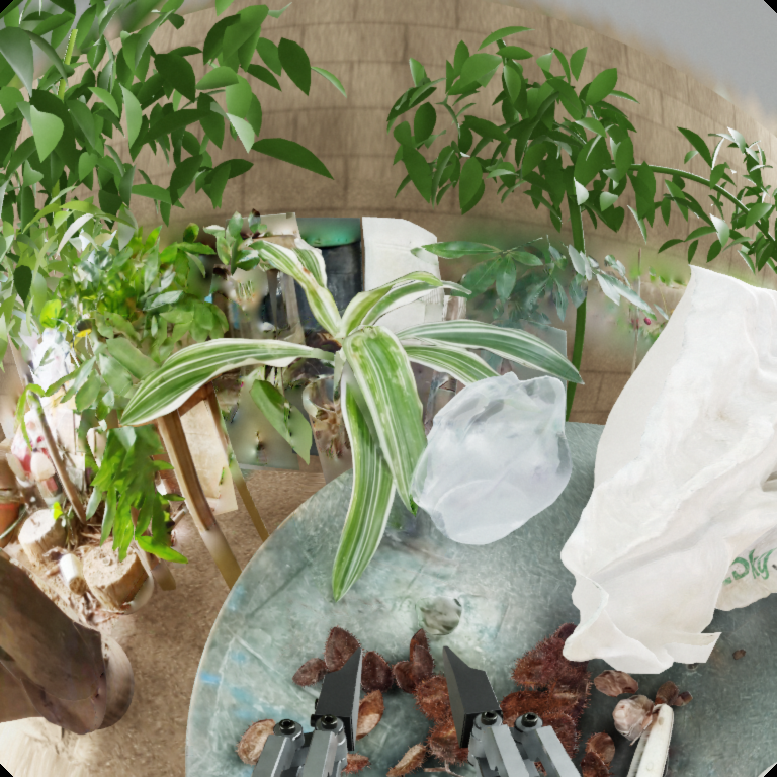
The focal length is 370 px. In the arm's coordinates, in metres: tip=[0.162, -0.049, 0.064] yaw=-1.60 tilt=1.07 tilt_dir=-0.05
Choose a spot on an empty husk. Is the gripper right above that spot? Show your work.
Empty husk: at (316, 674)
Where the gripper would land: (390, 722)
Offset right in the picture ≈ -0.060 m
Offset up in the picture ≈ 0.037 m
Picture right, in the arm's axes = (cos(yaw), sin(yaw)) = (cos(-1.60), sin(-1.60)) = (-0.029, -1.000)
Picture up, in the arm's axes = (-sin(yaw), cos(yaw)) = (1.000, -0.029)
Move = offset right × picture right + offset up × picture up = -0.060 × (-0.029, -1.000) + 0.037 × (1.000, -0.029) = (0.039, 0.059) m
Goal = tip + move = (0.162, -0.049) + (0.039, 0.059) = (0.201, 0.010) m
Distance to move = √(0.039² + 0.059²) = 0.071 m
Lined up (within 0.02 m)? 0.071 ≥ 0.02, so no
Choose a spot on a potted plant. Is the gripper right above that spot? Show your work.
Potted plant: at (371, 424)
Where the gripper would land: (390, 722)
Offset right in the picture ≈ -0.024 m
Offset up in the picture ≈ 0.268 m
Picture right, in the arm's axes = (cos(yaw), sin(yaw)) = (cos(-1.60), sin(-1.60)) = (-0.029, -1.000)
Picture up, in the arm's axes = (-sin(yaw), cos(yaw)) = (1.000, -0.029)
Move = offset right × picture right + offset up × picture up = -0.024 × (-0.029, -1.000) + 0.268 × (1.000, -0.029) = (0.269, 0.016) m
Goal = tip + move = (0.162, -0.049) + (0.269, 0.016) = (0.431, -0.033) m
Distance to move = √(0.269² + 0.016²) = 0.269 m
Lined up (within 0.02 m)? 0.269 ≥ 0.02, so no
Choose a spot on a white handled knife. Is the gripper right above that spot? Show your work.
White handled knife: at (656, 713)
Where the gripper would land: (390, 722)
Offset right in the picture ≈ 0.214 m
Offset up in the picture ≈ -0.043 m (measured parallel to the ground, though from here the point appears above the landing spot)
Picture right, in the arm's axes = (cos(yaw), sin(yaw)) = (cos(-1.60), sin(-1.60)) = (-0.029, -1.000)
Picture up, in the arm's axes = (-sin(yaw), cos(yaw)) = (1.000, -0.029)
Move = offset right × picture right + offset up × picture up = 0.214 × (-0.029, -1.000) + (-0.043) × (1.000, -0.029) = (-0.049, -0.213) m
Goal = tip + move = (0.162, -0.049) + (-0.049, -0.213) = (0.113, -0.262) m
Distance to move = √((-0.049)² + (-0.213)²) = 0.219 m
Lined up (within 0.02 m)? 0.219 ≥ 0.02, so no
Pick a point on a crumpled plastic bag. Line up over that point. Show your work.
Crumpled plastic bag: at (497, 431)
Where the gripper would land: (390, 722)
Offset right in the picture ≈ 0.123 m
Offset up in the picture ≈ 0.284 m
Picture right, in the arm's axes = (cos(yaw), sin(yaw)) = (cos(-1.60), sin(-1.60)) = (-0.029, -1.000)
Picture up, in the arm's axes = (-sin(yaw), cos(yaw)) = (1.000, -0.029)
Move = offset right × picture right + offset up × picture up = 0.123 × (-0.029, -1.000) + 0.284 × (1.000, -0.029) = (0.280, -0.131) m
Goal = tip + move = (0.162, -0.049) + (0.280, -0.131) = (0.442, -0.180) m
Distance to move = √(0.280² + (-0.131)²) = 0.309 m
Already lined up (within 0.02 m)? 0.309 ≥ 0.02, so no
